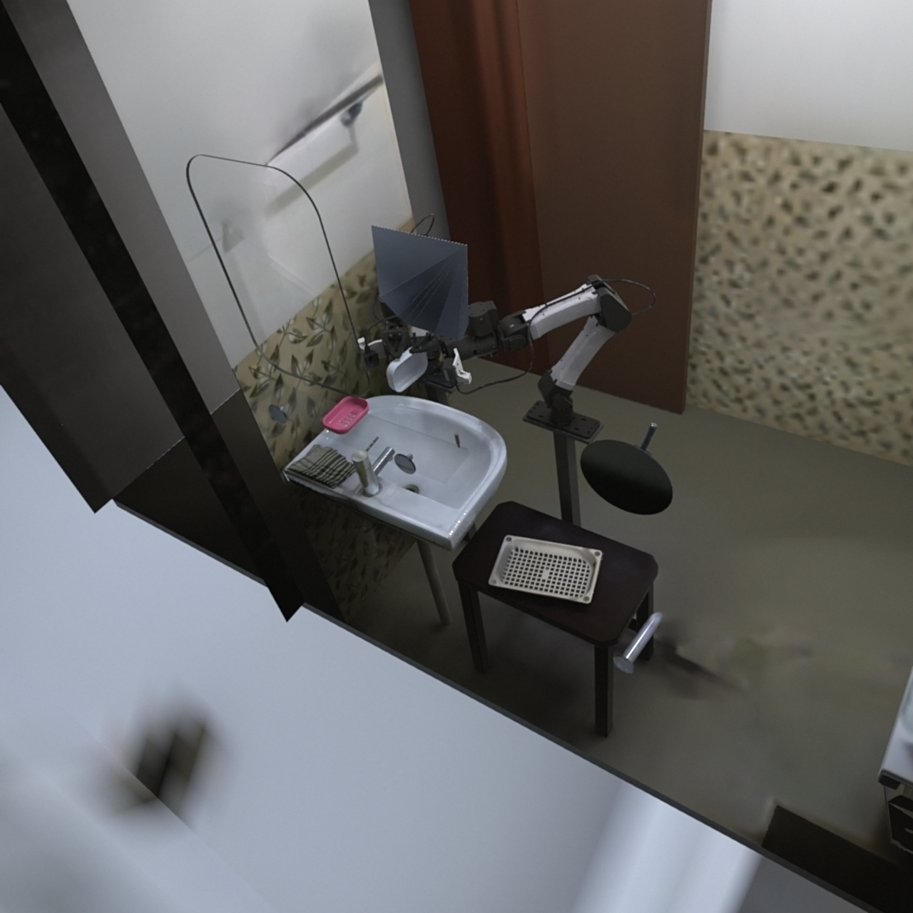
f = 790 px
the cream plastic grid basket len: 0.28 metres
nearer item, the clear glass shelf at (379, 444) vs the striped cloth: The clear glass shelf
